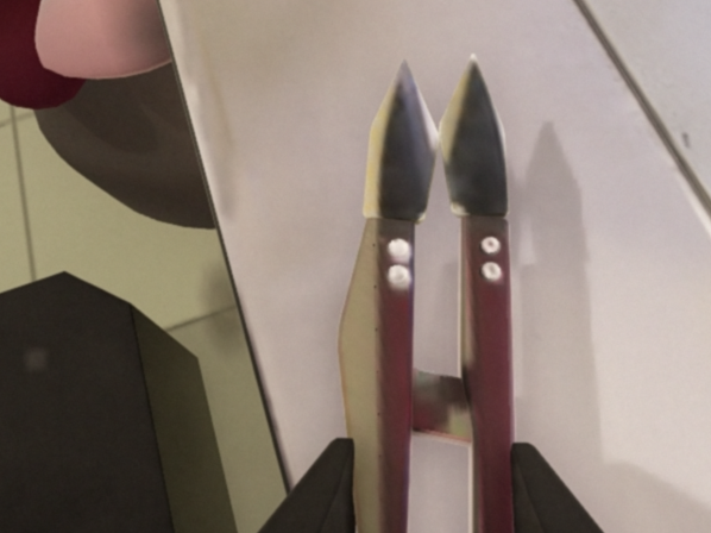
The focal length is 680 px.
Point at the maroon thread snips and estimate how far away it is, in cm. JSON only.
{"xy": [383, 294], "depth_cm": 11.6}
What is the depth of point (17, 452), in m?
0.649
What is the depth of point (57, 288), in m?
0.717
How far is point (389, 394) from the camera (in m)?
0.109
